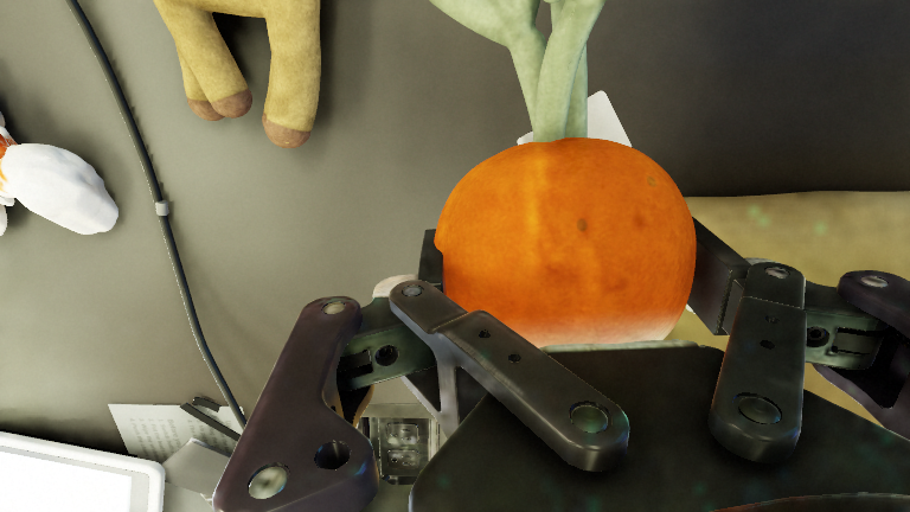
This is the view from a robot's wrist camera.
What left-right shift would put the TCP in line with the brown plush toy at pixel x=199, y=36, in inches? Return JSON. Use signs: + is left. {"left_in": 7.5}
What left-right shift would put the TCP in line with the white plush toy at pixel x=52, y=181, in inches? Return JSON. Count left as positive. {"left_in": 12.8}
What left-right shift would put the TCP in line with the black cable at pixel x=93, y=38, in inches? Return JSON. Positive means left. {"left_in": 11.2}
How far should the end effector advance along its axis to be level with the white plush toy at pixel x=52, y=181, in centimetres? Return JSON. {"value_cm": 18.8}
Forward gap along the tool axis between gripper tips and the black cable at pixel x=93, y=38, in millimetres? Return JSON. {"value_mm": 217}
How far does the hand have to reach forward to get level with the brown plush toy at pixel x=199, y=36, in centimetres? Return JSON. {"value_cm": 17.6}
